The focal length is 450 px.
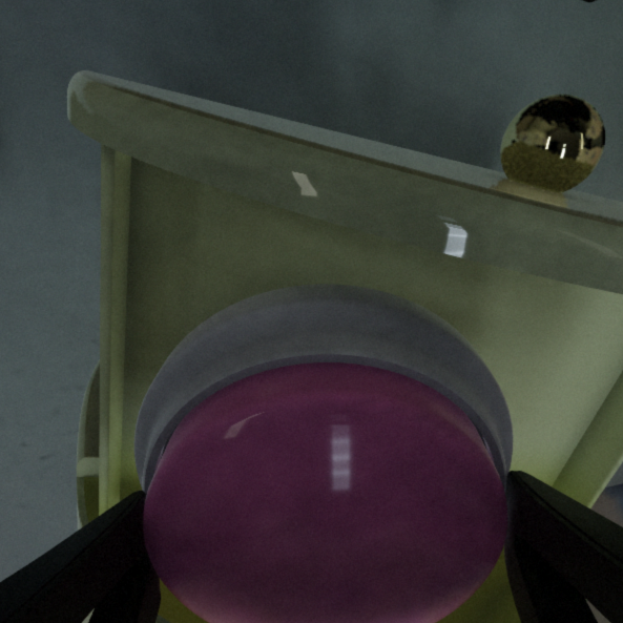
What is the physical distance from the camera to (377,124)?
29.0 centimetres

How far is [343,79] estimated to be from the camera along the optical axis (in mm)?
277

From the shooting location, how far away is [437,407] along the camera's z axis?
2.96 inches

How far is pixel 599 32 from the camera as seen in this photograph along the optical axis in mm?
285

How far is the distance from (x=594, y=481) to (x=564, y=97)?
152mm

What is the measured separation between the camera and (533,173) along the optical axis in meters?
0.093

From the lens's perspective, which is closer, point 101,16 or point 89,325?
point 101,16

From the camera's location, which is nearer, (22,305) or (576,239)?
(576,239)

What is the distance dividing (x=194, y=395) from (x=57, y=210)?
0.847 ft

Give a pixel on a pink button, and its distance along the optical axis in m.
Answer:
[257, 457], 0.071 m

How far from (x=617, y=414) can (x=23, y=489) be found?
16.84 inches

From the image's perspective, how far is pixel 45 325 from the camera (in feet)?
1.041

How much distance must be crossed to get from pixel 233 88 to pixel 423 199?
0.246 metres

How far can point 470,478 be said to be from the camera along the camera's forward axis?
74 mm

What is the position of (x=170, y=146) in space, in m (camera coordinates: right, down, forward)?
(-0.021, -0.025, 0.071)

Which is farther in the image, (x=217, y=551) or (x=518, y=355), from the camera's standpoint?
(x=518, y=355)

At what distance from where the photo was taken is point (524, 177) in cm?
9.5

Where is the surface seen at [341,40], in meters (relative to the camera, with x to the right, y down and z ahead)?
(0.018, -0.157, 0.268)
